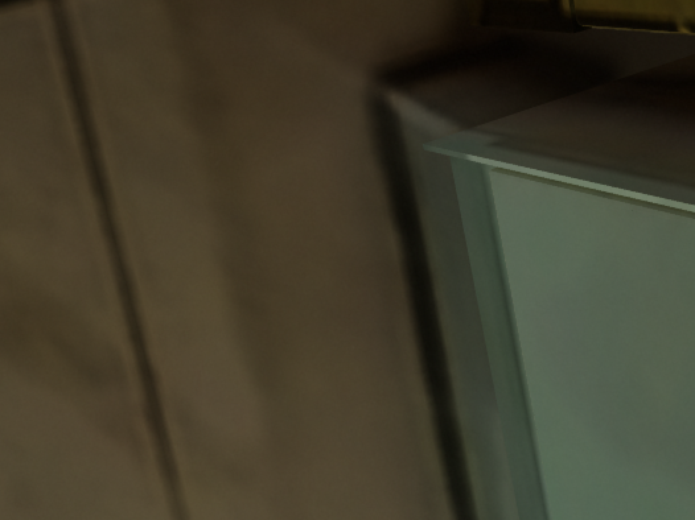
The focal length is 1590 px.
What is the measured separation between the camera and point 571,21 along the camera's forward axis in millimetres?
1005

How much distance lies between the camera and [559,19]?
3.335 ft

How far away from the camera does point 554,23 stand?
1.023 metres

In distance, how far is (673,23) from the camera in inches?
35.74
